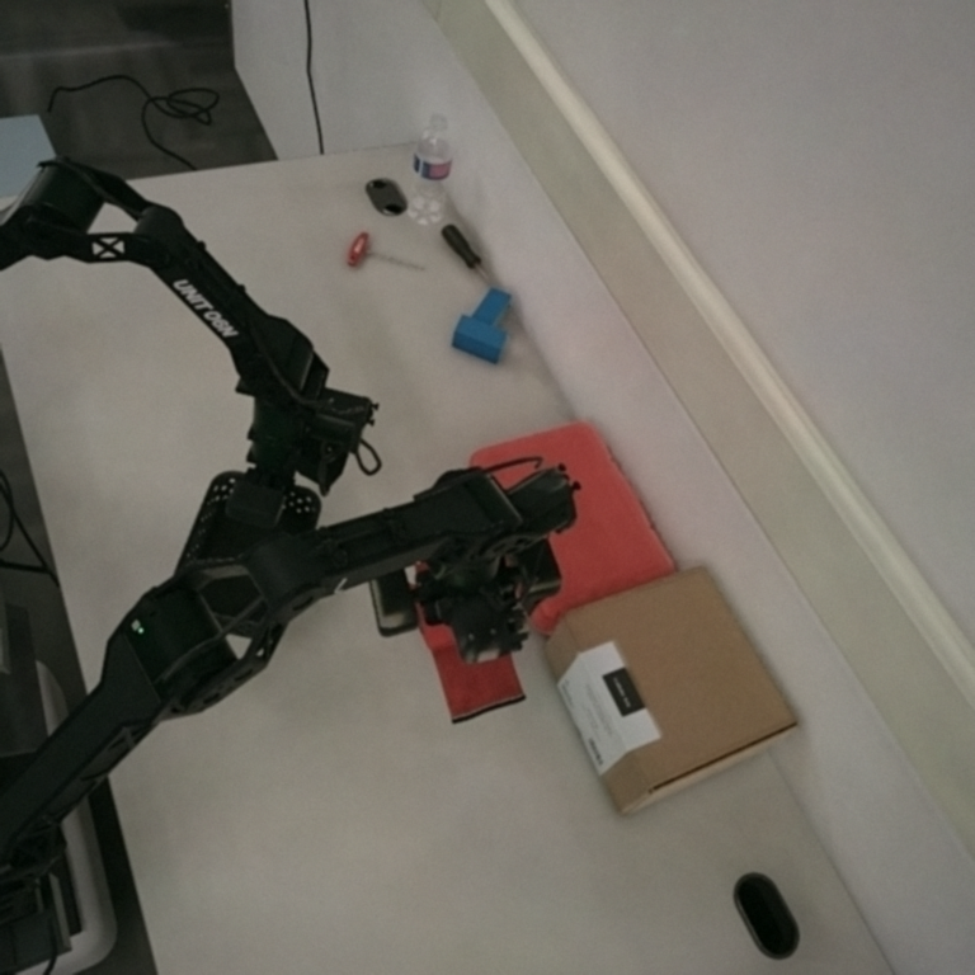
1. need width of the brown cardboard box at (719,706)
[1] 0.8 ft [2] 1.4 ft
1
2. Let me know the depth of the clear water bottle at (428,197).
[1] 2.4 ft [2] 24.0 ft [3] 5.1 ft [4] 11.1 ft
3
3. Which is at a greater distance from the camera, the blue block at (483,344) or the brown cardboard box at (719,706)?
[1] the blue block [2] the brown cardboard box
1
